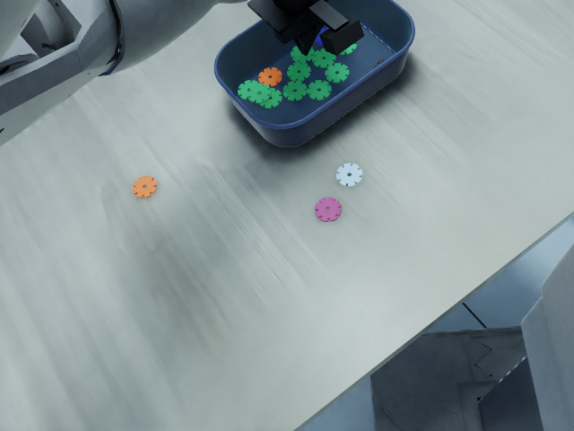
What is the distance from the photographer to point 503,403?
0.847 metres

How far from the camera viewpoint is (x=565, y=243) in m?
1.406

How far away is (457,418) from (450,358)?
4.23 inches

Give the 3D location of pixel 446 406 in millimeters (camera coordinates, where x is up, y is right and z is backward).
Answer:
(-347, 289, -1045)

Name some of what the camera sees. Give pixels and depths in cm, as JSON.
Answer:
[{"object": "dark blue storage box", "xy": [256, 45], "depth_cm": 77.6}, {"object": "green snowflake block", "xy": [338, 68], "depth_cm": 78.3}, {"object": "pale notched disc", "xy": [353, 173], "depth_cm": 71.0}, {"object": "orange block", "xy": [147, 182], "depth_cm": 74.7}]

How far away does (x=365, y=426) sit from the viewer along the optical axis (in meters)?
1.286

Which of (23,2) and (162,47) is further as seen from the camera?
(162,47)

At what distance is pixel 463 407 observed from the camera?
3.420 feet

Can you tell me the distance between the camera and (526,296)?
1.363 metres

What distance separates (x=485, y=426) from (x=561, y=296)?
607mm

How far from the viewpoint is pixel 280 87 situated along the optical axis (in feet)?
2.578

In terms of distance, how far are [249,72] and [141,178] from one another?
0.210 m

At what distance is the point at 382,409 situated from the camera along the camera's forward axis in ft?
3.475

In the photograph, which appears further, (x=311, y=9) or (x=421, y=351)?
(x=421, y=351)

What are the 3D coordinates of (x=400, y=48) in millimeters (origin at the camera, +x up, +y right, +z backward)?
(225, 153, -774)

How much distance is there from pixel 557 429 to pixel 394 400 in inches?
21.03

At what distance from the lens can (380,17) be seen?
30.57 inches

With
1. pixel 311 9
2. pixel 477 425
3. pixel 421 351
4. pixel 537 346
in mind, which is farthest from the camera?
pixel 421 351
